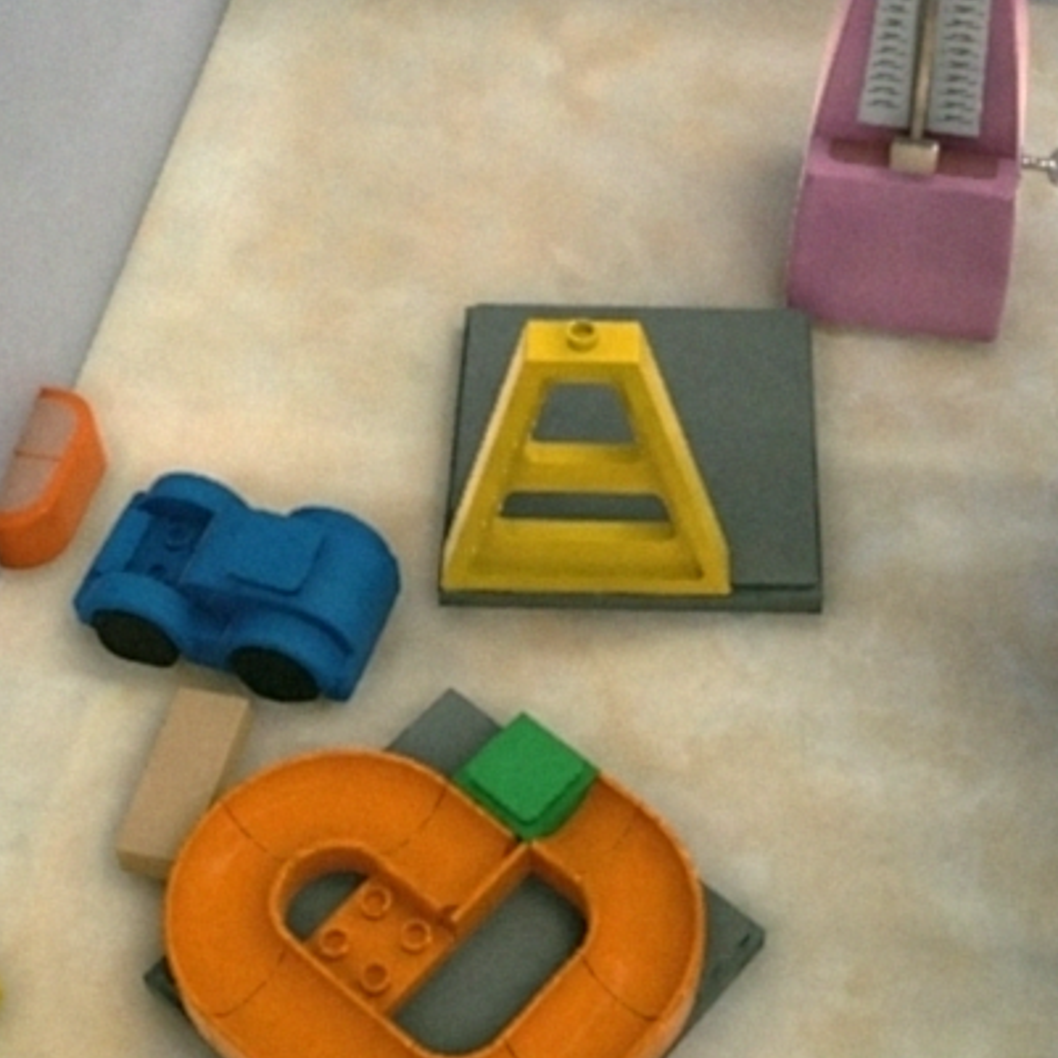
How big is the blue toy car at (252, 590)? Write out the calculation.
Actual size ≈ 9.7 cm
Edge pixels: (100, 548), (384, 627)
Size in the image = √((384 − 100)² + (627 − 548)²) = 295 px
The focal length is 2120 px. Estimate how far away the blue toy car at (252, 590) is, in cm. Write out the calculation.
Distance from the camera = focal length × actual size ÷ size in the image = 2120 × 9.7 ÷ 295 = 69.7 cm
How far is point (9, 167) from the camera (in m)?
0.692
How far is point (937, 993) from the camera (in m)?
0.617
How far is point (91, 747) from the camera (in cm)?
67.0
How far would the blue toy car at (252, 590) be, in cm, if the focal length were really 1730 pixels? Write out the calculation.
Distance from the camera = focal length × actual size ÷ size in the image = 1730 × 9.7 ÷ 295 = 56.9 cm
